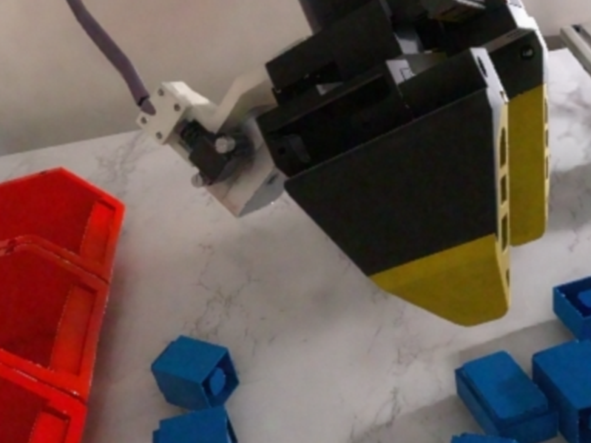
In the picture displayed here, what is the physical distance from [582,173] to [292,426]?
1.028 feet

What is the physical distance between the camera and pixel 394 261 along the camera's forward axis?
0.625 feet

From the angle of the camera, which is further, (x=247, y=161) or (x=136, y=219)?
(x=136, y=219)

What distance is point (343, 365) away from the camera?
0.437 meters

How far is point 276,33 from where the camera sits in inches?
32.46

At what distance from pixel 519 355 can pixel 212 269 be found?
0.791ft

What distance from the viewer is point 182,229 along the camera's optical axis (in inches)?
24.10

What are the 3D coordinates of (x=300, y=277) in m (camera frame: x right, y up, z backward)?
(0.003, -0.042, -0.521)

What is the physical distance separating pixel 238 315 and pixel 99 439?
0.130 metres

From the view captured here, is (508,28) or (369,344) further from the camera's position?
(369,344)

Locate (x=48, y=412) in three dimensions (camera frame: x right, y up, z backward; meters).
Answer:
(-0.147, -0.114, -0.396)

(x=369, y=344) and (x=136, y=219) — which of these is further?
(x=136, y=219)

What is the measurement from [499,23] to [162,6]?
642 millimetres

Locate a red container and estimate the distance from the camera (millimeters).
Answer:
(82, 218), 606 millimeters

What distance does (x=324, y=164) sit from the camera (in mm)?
194

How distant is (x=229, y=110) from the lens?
0.259 m

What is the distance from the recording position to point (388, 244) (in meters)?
0.190

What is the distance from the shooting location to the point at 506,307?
0.664 feet
